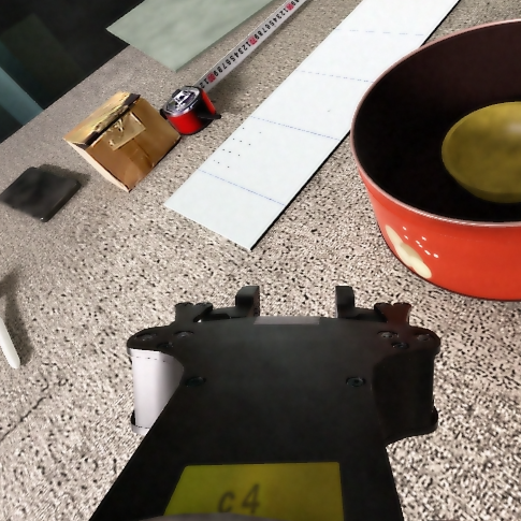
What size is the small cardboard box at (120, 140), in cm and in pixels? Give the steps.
Actual size ≈ 10.9 cm
Edges: (94, 167), (153, 108)
Size in pixels = √((153 − 94)² + (167 − 108)²) = 83 px
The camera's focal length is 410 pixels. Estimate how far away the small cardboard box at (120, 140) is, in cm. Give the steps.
Depth = focal length × actual size / size in pixels = 410 × 10.9 / 83 = 53.8 cm
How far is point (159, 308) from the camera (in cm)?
39.9
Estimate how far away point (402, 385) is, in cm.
11.0
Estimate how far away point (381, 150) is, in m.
0.39
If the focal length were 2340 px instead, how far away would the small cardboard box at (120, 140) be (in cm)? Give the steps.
Depth = focal length × actual size / size in pixels = 2340 × 10.9 / 83 = 307.3 cm
